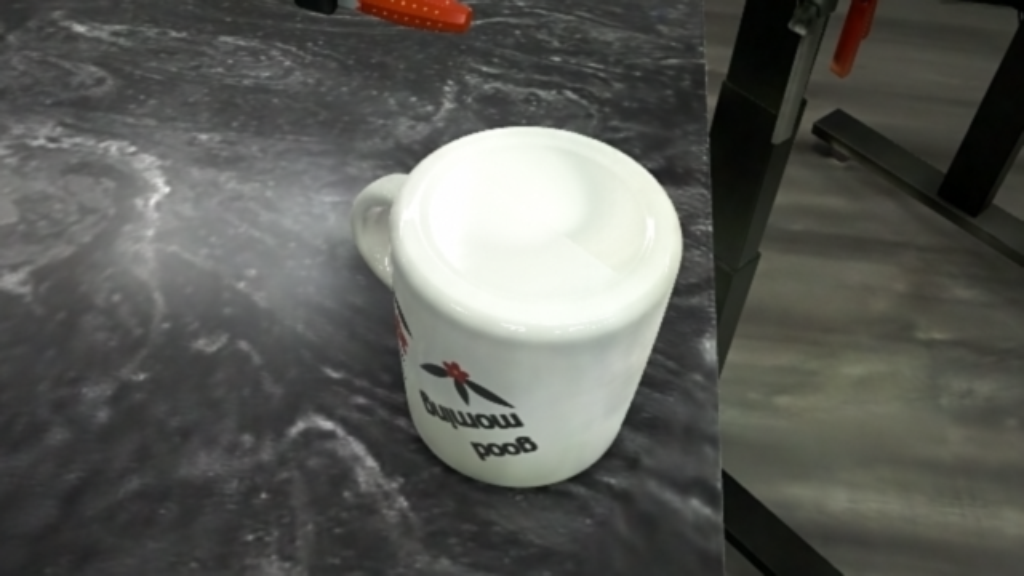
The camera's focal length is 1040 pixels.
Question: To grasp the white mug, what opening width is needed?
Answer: About 0.102 m.

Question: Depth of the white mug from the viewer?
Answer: About 0.341 m.

